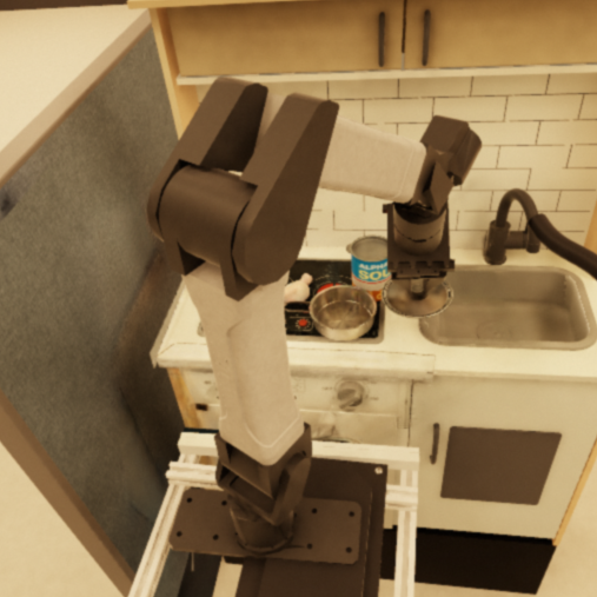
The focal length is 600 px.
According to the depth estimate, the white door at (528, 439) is 0.893 m from the camera.
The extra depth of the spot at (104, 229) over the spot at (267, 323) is 0.575 m.
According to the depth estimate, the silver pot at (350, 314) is 0.903 m from the camera.
